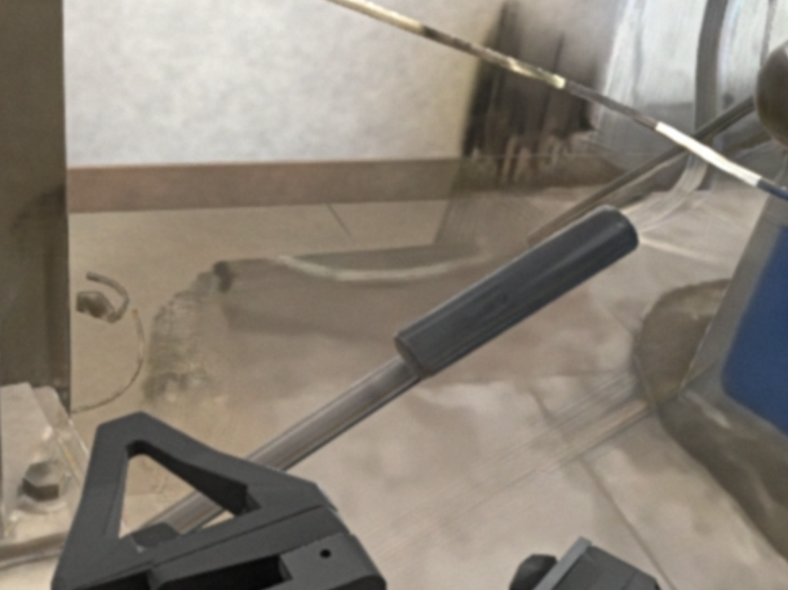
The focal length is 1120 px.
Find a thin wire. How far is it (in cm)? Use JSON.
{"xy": [588, 93], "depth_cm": 82.2}
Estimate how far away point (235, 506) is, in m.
0.281
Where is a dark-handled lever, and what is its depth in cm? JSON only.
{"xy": [599, 243], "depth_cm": 42.7}
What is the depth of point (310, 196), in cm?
171.4
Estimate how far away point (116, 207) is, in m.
1.634
